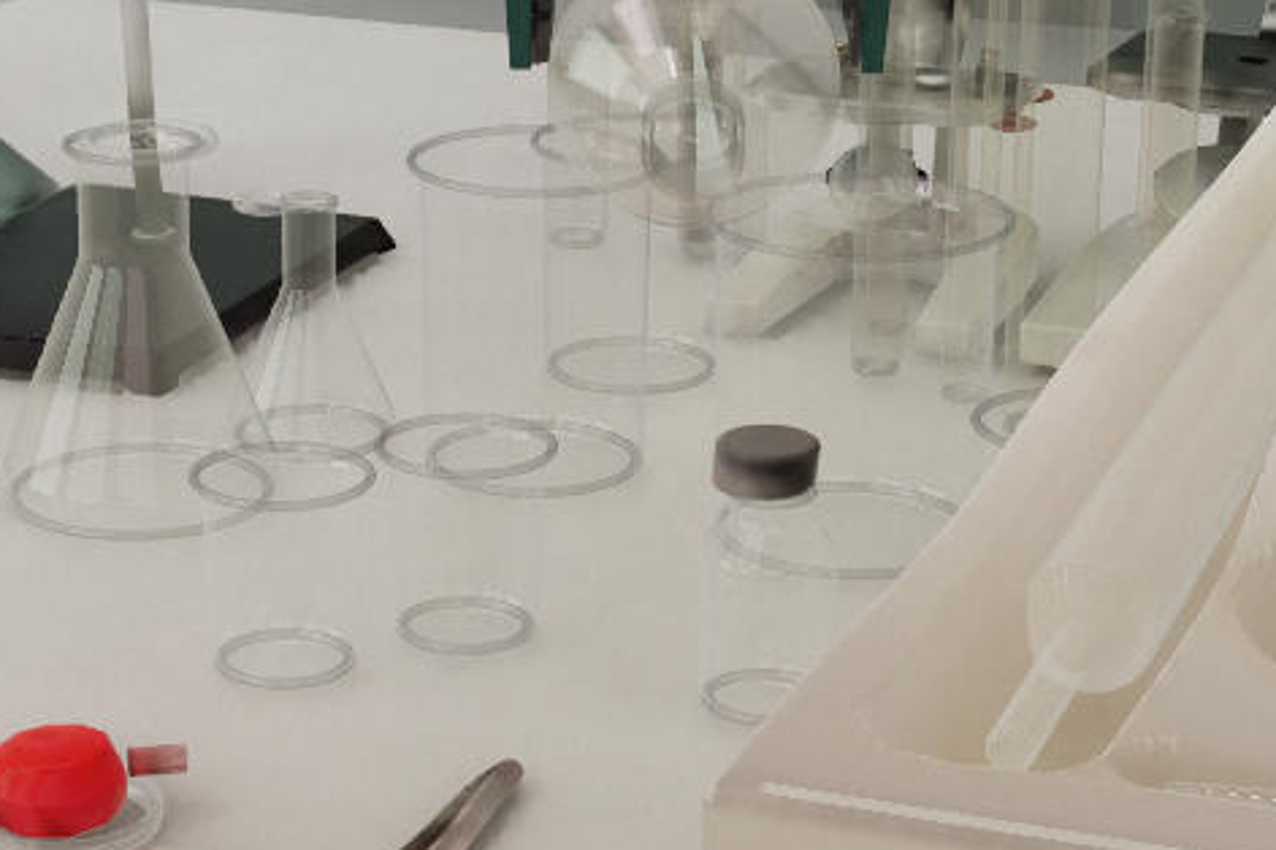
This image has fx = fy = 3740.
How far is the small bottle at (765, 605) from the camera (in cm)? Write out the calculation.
True span ≈ 3.3 cm
Endpoints: (702, 605), (837, 605)
Apparent span = 837 - 702 = 135 px
Depth = focal length × true span / apparent span = 3740 × 3.3 / 135 = 91.4 cm
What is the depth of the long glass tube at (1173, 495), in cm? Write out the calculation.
True span ≈ 2.4 cm
Endpoints: (1113, 456), (1224, 529)
Apparent span = √((1224 - 1113)² + (529 - 456)²) = 133 px
Depth = focal length × true span / apparent span = 3740 × 2.4 / 133 = 67.5 cm
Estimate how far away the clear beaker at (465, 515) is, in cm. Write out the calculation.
True span ≈ 6.7 cm
Endpoints: (465, 414), (465, 655)
Apparent span = 655 - 414 = 241 px
Depth = focal length × true span / apparent span = 3740 × 6.7 / 241 = 104.0 cm
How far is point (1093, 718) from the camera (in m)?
0.648
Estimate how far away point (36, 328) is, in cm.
123.0
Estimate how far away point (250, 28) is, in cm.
170.4
